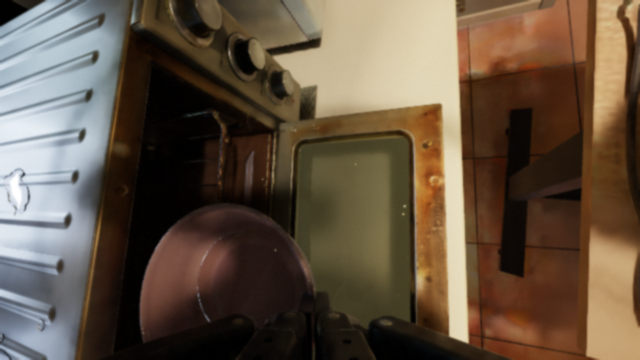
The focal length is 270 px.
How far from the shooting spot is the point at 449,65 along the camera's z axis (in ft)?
1.106

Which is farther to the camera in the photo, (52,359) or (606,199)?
(606,199)

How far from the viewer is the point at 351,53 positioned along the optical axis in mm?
395

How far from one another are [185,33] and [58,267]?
18.0 cm

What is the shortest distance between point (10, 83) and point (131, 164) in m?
0.183

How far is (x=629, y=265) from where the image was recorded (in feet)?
1.172

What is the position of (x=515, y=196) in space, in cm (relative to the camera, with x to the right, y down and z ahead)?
(64.3, 5.4, 87.3)

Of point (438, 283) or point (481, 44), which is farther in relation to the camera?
point (481, 44)

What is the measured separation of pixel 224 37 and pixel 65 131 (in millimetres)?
145

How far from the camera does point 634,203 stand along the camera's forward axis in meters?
0.359

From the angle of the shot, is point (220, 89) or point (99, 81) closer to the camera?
point (99, 81)

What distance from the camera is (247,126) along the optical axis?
0.324 meters

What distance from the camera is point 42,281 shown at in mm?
172

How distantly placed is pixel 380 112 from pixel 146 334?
0.273 metres

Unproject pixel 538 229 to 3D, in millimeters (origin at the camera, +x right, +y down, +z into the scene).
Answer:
(837, 190, 1016)

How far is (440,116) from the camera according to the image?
0.874 ft

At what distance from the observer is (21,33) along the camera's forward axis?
9.67 inches
